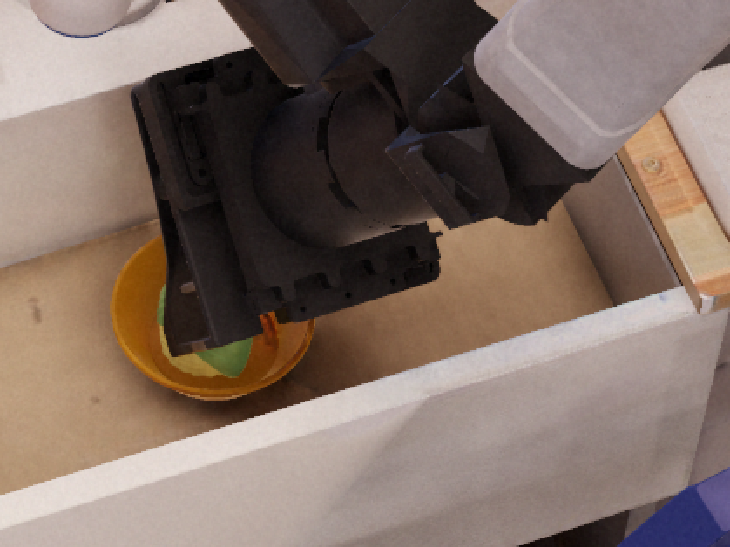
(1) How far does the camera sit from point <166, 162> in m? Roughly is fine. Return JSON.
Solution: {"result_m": 1.5}
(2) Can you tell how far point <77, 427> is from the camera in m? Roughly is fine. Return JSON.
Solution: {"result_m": 1.6}
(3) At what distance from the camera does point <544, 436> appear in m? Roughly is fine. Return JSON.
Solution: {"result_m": 1.6}
